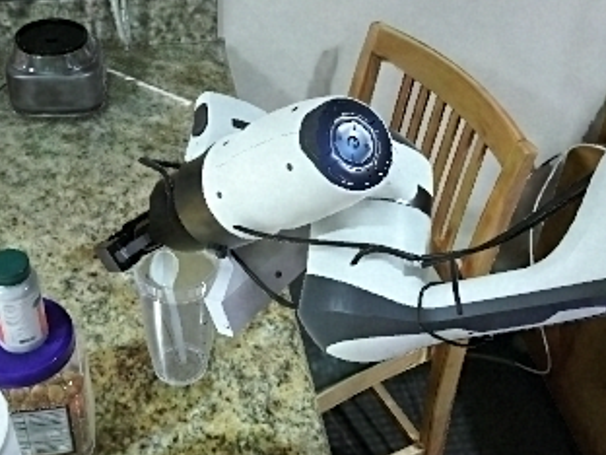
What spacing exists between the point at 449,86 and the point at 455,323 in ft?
3.32

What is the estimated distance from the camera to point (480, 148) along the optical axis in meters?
1.52

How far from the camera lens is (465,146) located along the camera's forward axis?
1.57 m

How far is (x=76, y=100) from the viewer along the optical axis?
1.48 meters

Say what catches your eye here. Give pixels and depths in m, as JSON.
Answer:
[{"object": "pill bottle", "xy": [24, 312], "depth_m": 0.848}, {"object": "dark grey appliance", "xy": [68, 65], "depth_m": 1.454}, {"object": "wooden chair", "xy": [375, 49], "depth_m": 1.700}]

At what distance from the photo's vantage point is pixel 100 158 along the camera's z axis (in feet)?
4.66

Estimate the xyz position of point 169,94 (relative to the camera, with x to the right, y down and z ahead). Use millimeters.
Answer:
(-240, -240, 1569)

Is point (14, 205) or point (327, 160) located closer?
point (327, 160)

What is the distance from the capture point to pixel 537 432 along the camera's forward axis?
2.27m

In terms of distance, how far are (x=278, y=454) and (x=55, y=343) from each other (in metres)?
0.30

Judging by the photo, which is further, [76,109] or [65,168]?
[76,109]

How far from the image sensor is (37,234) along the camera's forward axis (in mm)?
1274

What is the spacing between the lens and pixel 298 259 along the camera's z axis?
2.573ft

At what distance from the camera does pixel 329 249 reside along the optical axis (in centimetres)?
66.4

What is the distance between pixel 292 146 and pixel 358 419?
1.75 meters

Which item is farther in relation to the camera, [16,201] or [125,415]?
[16,201]

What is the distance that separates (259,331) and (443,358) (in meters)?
0.63

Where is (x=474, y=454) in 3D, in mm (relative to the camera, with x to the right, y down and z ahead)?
(431, 568, 2202)
